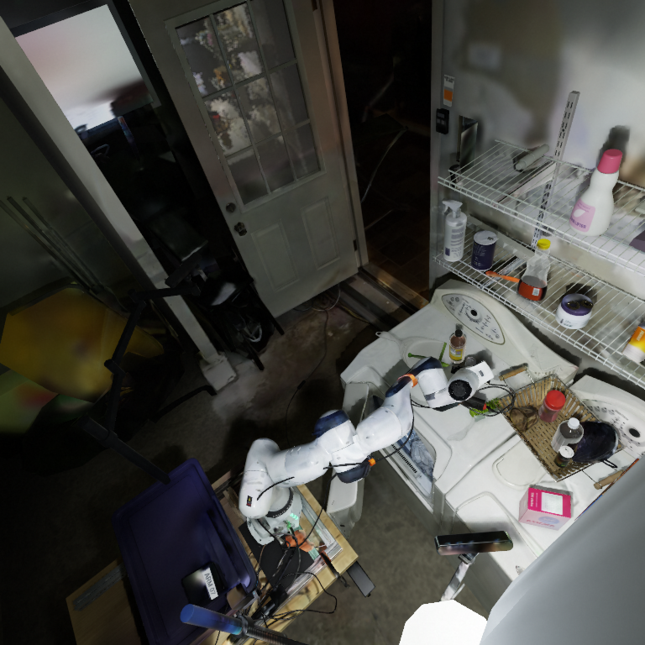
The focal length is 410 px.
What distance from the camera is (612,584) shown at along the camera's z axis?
0.165ft

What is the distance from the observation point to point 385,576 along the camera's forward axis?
6.871 feet

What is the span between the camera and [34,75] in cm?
150.9

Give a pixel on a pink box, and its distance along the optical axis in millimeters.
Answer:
[538,513], 1231 millimeters

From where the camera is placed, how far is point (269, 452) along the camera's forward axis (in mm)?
1310

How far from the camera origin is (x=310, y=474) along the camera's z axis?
1156mm

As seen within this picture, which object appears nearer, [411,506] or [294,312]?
[411,506]

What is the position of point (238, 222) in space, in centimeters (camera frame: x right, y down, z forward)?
(-50.5, -60.2, 248.2)

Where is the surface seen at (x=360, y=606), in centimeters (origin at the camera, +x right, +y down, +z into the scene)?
(18.9, 140.9, 203.3)

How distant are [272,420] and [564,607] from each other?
2816mm

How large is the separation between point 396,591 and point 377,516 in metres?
0.357

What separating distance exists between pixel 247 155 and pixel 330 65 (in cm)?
65.3

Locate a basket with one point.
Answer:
(603,482)

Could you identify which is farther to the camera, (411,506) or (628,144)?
(411,506)

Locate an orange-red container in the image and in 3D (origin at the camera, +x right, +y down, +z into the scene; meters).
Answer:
(531, 284), at (0.740, -0.135, 1.454)

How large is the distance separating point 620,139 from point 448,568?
78.29 inches

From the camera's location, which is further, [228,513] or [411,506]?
[411,506]

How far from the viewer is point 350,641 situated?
6.417 feet

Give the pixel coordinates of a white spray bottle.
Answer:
(450, 236)

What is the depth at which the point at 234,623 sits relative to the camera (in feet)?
3.353

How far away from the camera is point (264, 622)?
4.563ft
